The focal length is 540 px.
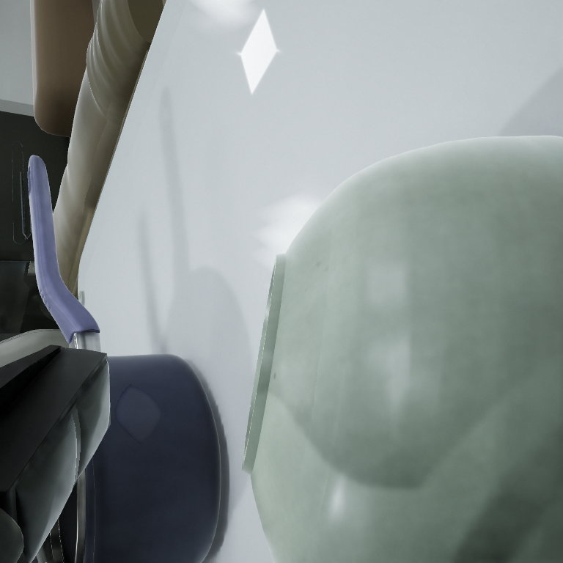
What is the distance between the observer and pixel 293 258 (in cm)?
11.8

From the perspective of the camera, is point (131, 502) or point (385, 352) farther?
point (131, 502)

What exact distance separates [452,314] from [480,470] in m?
0.022

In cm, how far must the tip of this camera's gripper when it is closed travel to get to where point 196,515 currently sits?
24.2

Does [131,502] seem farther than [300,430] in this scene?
Yes

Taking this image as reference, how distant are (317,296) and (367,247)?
13 millimetres

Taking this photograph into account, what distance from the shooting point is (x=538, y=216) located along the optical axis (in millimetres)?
88

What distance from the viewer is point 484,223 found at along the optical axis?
0.089m

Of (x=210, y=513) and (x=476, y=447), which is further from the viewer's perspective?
(x=210, y=513)

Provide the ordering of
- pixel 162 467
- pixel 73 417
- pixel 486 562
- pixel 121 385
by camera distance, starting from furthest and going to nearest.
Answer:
pixel 121 385, pixel 162 467, pixel 73 417, pixel 486 562

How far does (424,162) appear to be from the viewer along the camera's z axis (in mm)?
108

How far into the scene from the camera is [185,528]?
0.328 metres

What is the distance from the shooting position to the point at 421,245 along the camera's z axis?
9.0 cm

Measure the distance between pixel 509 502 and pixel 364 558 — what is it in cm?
2.5

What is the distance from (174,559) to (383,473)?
302 mm

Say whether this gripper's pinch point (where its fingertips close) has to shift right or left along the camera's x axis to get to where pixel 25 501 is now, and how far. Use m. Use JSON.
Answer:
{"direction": "left", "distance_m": 0.044}

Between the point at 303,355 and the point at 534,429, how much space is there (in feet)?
0.128

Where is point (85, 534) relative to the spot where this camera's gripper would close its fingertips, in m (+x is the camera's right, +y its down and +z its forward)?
(-0.111, 0.108, 0.170)

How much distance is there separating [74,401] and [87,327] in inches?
12.00

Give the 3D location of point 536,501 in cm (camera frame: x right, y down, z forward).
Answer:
(3.5, 3.0, 7.4)

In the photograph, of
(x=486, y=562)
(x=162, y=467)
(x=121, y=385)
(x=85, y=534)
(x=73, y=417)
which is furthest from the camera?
(x=121, y=385)

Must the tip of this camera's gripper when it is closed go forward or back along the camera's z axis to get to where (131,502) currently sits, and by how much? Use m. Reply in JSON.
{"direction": "forward", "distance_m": 0.186}

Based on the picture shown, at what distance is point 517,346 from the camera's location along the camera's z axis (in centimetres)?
7.8

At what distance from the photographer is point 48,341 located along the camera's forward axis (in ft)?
3.983

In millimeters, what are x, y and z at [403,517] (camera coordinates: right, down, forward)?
(18, 35, 80)

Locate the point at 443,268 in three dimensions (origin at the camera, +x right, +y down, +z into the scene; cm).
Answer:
(2.6, -0.2, 8.6)

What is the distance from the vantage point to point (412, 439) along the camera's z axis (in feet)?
0.261
